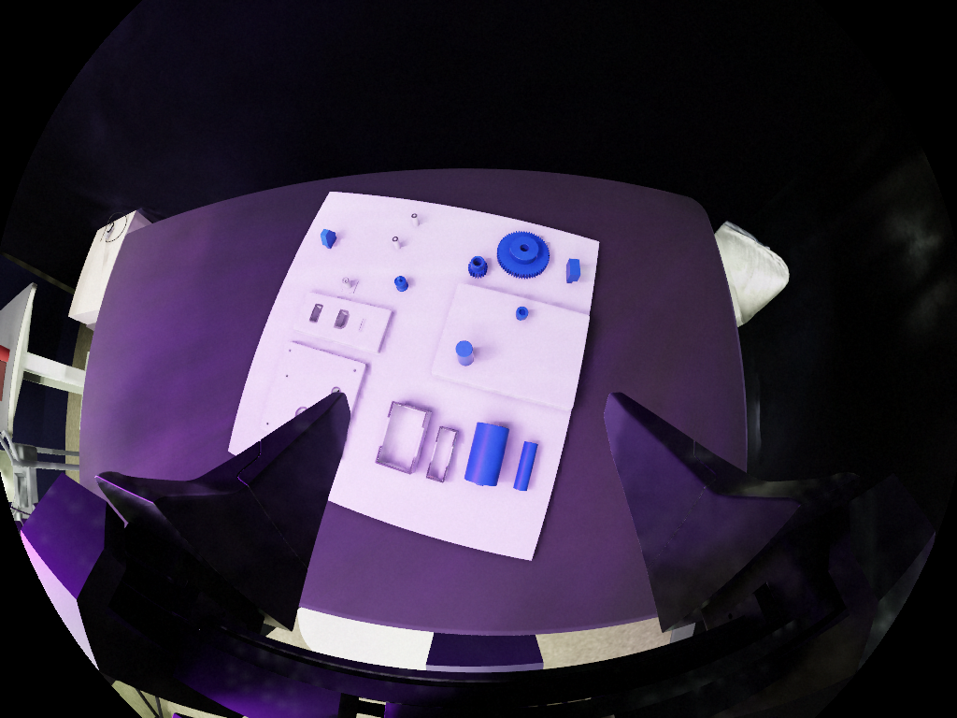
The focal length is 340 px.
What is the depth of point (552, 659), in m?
0.952
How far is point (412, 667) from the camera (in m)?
0.718
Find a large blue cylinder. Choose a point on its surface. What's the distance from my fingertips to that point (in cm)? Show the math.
Where the fingertips would meet: at (477, 408), depth ≈ 10.8 cm
Large blue cylinder: at (485, 447), depth ≈ 30.7 cm
Ahead = object depth - fingertip depth = 30.7 - 10.8 = 19.9 cm
Right of the fingertips ≈ 0.7 cm
Down from the fingertips ≈ 6.6 cm
Distance = √(ahead² + right² + down²) = √(19.9² + 0.7² + 6.6²) = 21.0 cm
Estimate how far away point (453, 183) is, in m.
0.425
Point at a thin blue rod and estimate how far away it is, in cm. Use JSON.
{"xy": [528, 466], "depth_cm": 32.0}
